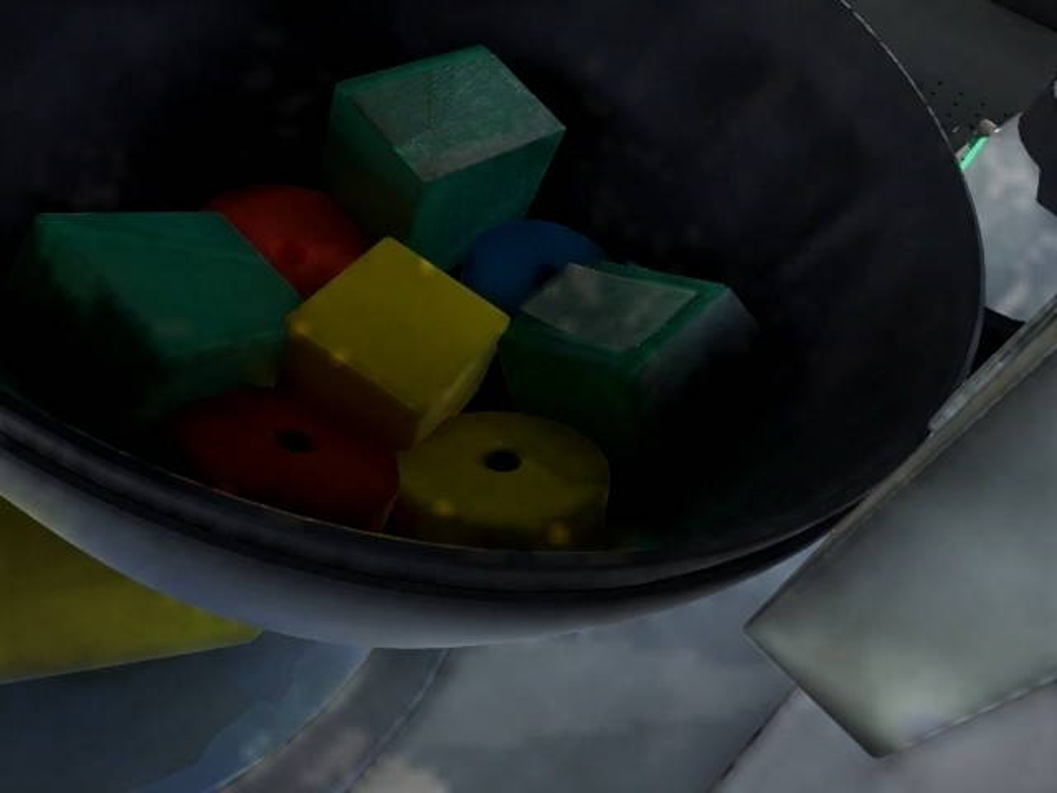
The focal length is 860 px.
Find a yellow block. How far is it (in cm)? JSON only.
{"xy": [430, 339], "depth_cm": 14.1}
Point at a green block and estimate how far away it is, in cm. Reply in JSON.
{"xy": [164, 280], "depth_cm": 12.3}
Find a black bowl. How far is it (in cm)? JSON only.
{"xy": [388, 622], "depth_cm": 8.4}
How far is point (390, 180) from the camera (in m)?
0.154
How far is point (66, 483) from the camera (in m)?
0.073
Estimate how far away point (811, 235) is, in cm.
16.8
